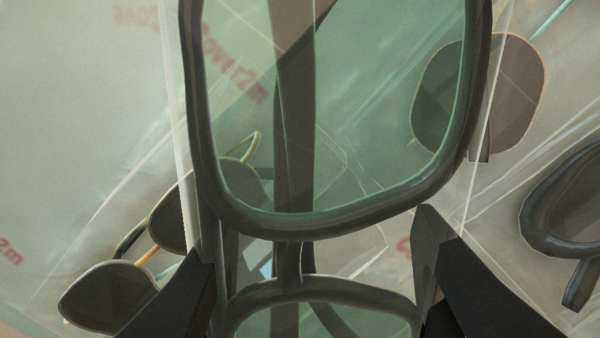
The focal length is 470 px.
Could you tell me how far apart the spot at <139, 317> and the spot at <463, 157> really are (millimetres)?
66 mm
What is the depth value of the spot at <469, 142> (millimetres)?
89 mm
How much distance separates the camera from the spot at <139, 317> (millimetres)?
79 mm
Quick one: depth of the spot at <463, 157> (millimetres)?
90 mm
